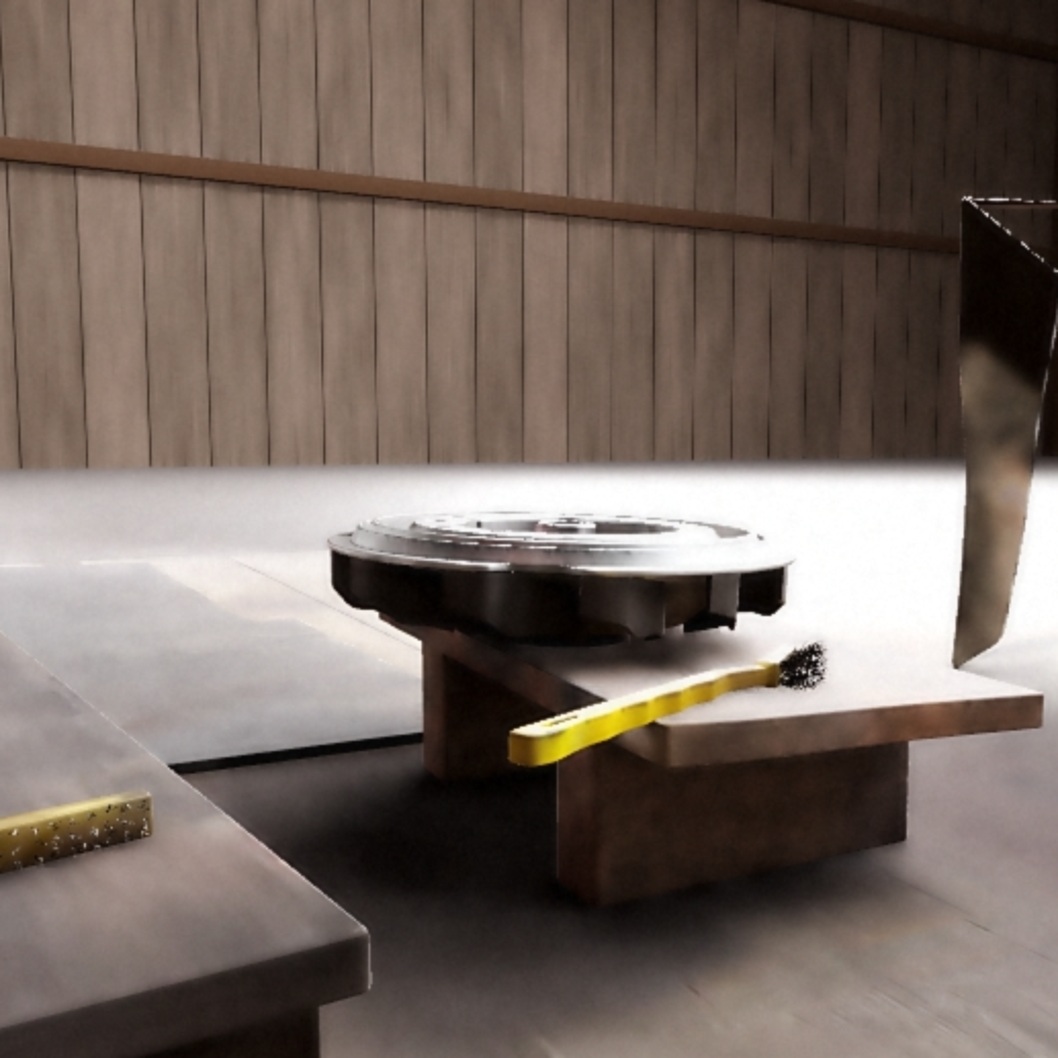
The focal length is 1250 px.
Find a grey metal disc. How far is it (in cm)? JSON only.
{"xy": [506, 563], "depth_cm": 47.6}
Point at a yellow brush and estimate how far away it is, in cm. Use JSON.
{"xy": [805, 670], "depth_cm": 47.4}
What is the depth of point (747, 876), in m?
0.508
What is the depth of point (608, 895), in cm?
47.5
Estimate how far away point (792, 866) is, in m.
0.519
